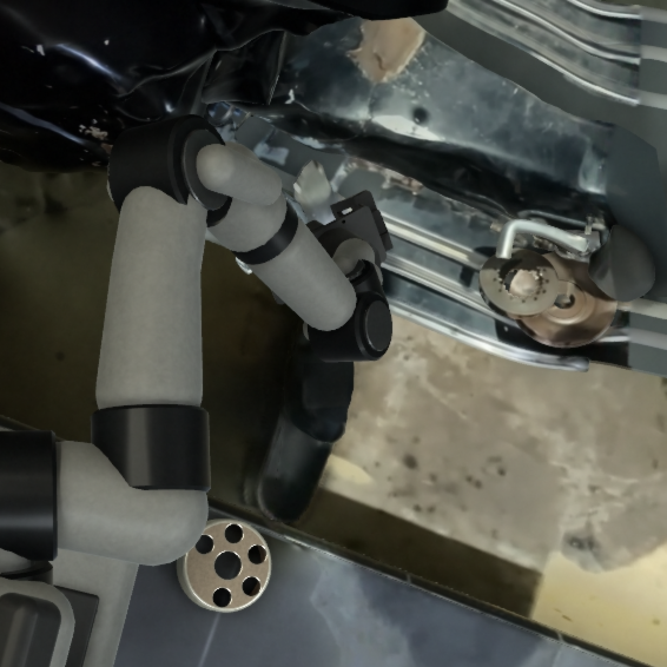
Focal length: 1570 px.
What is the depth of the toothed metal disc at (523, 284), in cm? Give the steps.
Physical size ≈ 9.1 cm
Edges: (478, 284), (558, 284)
Apparent size = 558 − 478 = 80 px
Depth = focal length × physical size ÷ apparent size = 1570 × 9.1 ÷ 80 = 178.6 cm
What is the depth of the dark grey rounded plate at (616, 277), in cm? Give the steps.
Physical size ≈ 6.9 cm
Edges: (601, 288), (645, 244)
Apparent size = √((645 − 601)² + (288 − 244)²) = 62 px
Depth = focal length × physical size ÷ apparent size = 1570 × 6.9 ÷ 62 = 174.7 cm
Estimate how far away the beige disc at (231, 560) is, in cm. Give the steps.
Physical size ≈ 10.5 cm
Edges: (197, 604), (255, 530)
Apparent size = √((255 − 197)² + (604 − 530)²) = 94 px
Depth = focal length × physical size ÷ apparent size = 1570 × 10.5 ÷ 94 = 175.4 cm
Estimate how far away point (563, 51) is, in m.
1.870
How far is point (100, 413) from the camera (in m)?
1.144
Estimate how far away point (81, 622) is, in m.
1.526
